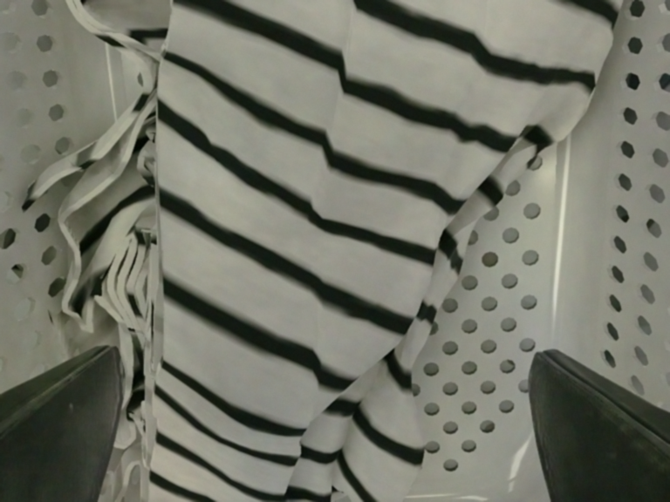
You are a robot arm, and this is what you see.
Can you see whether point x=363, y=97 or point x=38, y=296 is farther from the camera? Point x=38, y=296 is the farther one.
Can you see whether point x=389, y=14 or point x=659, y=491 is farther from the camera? Point x=389, y=14 is the farther one.
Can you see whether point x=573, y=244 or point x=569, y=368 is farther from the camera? Point x=573, y=244 is the farther one.
